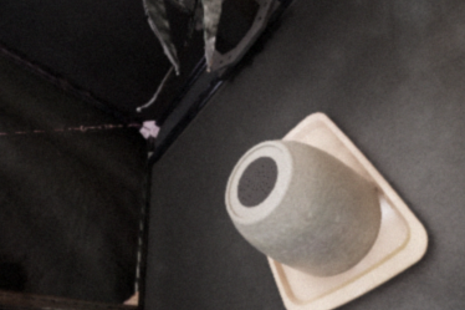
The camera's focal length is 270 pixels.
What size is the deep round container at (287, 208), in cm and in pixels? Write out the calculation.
Actual span: about 14.4 cm
Edges: (232, 172), (374, 243)
Span in pixels = sqrt((374 - 232)^2 + (243 - 172)^2) = 159 px
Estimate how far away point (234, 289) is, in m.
0.360
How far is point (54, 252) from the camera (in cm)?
48.0
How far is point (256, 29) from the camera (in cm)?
53.2
